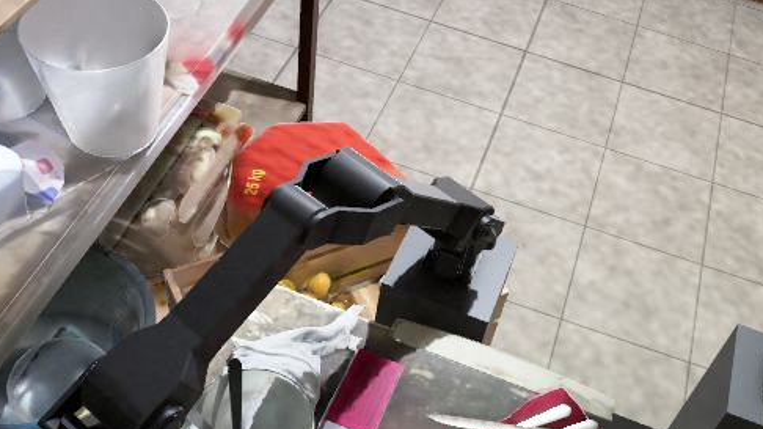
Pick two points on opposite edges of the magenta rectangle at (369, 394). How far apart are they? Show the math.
True span: about 5.2 cm
Edges: (342, 382), (385, 402)
Span in pixels = sqrt((385 - 342)^2 + (402 - 382)^2) = 47 px
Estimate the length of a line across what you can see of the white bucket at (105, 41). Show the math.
True span: about 18.2 cm
Edges: (48, 95), (169, 31)
Span in pixels = sqrt((169 - 48)^2 + (95 - 31)^2) = 137 px
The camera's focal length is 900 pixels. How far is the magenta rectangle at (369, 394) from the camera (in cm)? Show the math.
Distance from the camera = focal length * true span / span in pixels = 900 * 5.2 / 47 = 99.6 cm
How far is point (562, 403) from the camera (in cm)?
102.4
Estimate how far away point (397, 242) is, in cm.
179.1
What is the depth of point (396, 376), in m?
0.99
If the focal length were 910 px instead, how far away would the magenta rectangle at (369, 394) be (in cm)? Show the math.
Distance from the camera = focal length * true span / span in pixels = 910 * 5.2 / 47 = 100.7 cm
